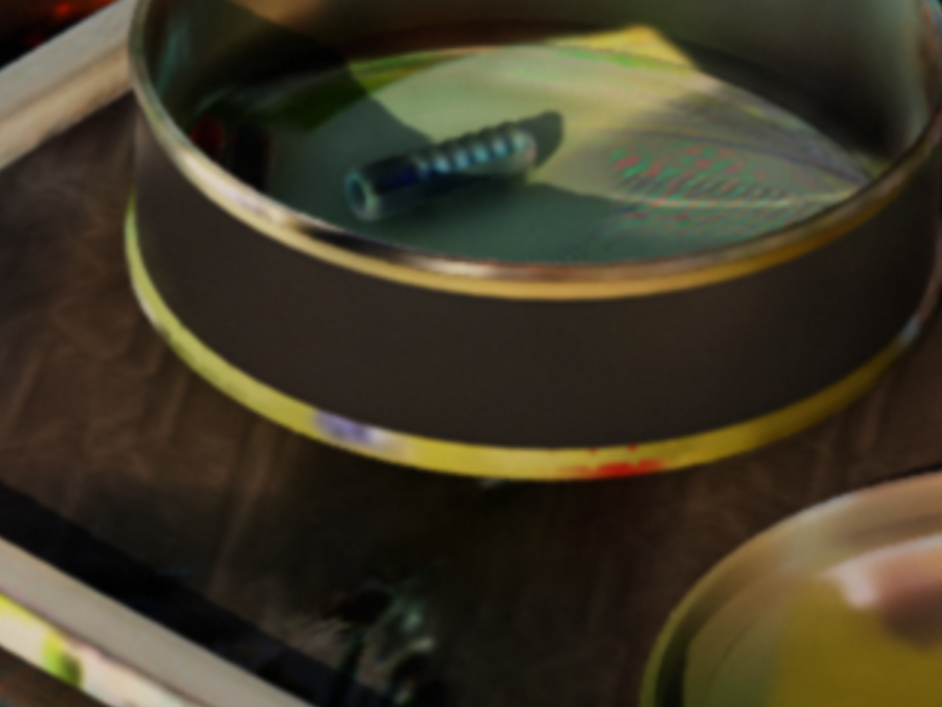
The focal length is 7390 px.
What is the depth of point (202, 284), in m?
1.140
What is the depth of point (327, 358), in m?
1.125
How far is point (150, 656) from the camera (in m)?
1.068
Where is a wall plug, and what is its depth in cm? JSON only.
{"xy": [446, 175], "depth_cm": 118.0}
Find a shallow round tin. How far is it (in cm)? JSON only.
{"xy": [565, 345], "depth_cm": 111.3}
